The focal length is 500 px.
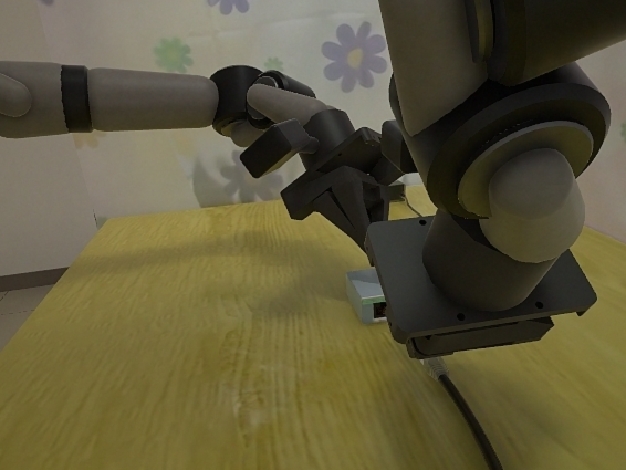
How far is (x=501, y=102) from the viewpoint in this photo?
0.454 feet

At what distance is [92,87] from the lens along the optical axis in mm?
468

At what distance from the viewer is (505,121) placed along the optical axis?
0.141 meters

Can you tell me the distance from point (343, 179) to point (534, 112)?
0.274m

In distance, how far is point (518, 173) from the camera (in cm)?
14.6

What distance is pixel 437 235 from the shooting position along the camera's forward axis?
231 millimetres

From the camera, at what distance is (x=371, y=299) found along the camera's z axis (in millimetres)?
398

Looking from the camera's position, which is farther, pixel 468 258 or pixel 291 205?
pixel 291 205

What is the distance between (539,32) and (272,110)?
368 millimetres

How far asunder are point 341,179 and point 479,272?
21.0cm

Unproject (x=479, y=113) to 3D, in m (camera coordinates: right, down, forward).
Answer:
(0.046, -0.034, 0.141)

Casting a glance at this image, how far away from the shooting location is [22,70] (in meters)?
0.451

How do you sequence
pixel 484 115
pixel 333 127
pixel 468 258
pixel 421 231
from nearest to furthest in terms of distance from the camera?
pixel 484 115
pixel 468 258
pixel 421 231
pixel 333 127

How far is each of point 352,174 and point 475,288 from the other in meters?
0.205

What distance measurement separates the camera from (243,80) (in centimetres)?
51.4

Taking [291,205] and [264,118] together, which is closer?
[291,205]

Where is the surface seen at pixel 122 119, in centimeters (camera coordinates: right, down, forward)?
(-18.6, -11.2, 48.7)
